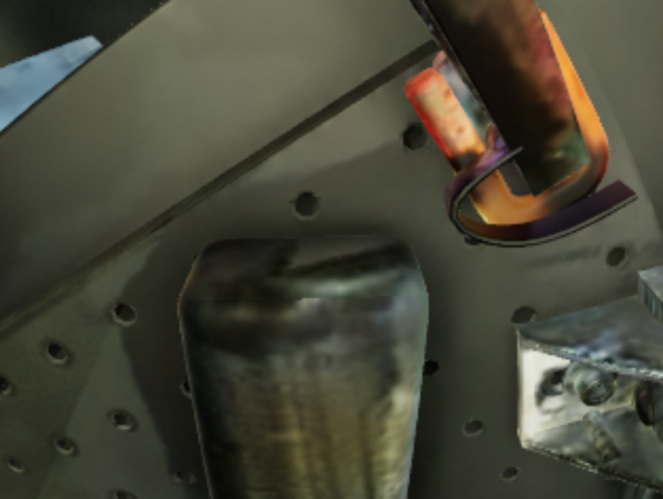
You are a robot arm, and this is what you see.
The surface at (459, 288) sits five inches from the camera.
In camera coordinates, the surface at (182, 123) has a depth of five inches.
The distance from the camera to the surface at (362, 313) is four inches.
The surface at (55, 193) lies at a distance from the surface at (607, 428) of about six inches.
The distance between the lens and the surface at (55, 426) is six inches.
